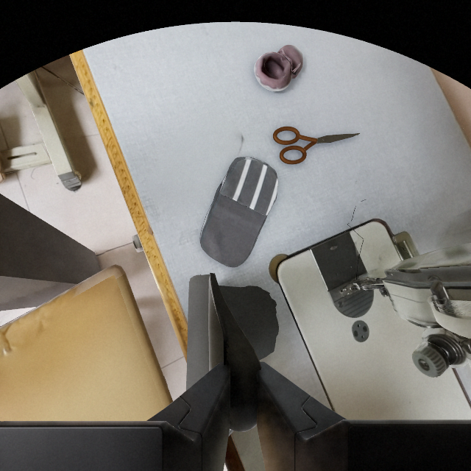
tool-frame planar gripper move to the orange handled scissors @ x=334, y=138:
right: 140 millimetres and up: 192 millimetres
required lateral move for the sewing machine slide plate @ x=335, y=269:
right
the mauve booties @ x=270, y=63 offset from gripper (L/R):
right: 48 millimetres
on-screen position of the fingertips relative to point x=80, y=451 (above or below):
above
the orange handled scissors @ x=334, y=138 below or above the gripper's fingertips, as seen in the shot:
above
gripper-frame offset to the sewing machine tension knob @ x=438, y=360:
right: 148 millimetres, down: 38 millimetres and forward: 93 millimetres
